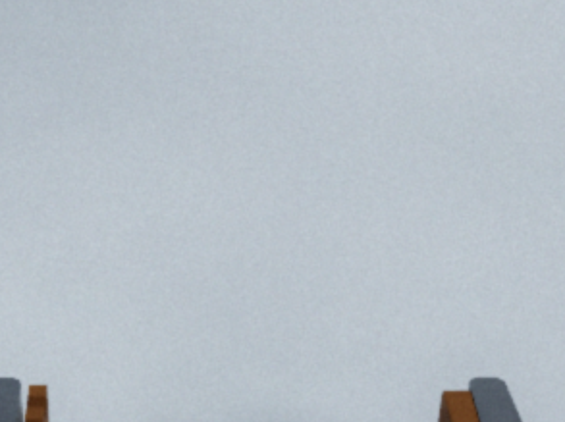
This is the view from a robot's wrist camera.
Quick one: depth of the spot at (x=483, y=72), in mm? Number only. 221
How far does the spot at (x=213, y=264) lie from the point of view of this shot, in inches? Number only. 8.6
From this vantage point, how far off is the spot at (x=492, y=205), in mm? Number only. 221
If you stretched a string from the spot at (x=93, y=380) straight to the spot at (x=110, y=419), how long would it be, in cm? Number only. 0.6
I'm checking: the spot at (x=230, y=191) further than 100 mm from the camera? yes
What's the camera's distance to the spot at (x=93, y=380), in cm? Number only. 21.5
